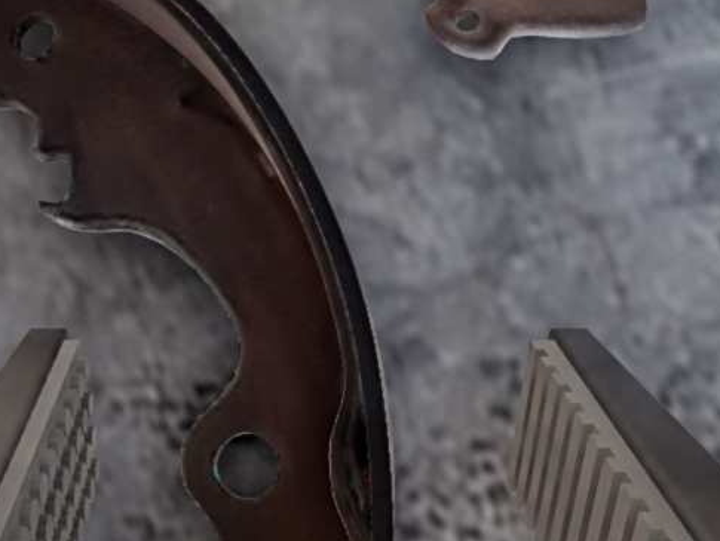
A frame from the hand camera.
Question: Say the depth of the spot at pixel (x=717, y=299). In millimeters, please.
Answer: Approximately 156 mm.

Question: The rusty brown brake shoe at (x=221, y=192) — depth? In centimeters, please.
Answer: 14.3 cm or so.

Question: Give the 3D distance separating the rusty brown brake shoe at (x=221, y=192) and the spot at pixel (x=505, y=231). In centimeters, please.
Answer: About 5.4 cm, straight-line.

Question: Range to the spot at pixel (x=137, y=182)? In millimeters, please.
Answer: Around 144 mm.

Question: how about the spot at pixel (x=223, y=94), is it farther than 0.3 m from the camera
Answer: no

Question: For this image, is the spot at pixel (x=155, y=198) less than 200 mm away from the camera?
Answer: yes

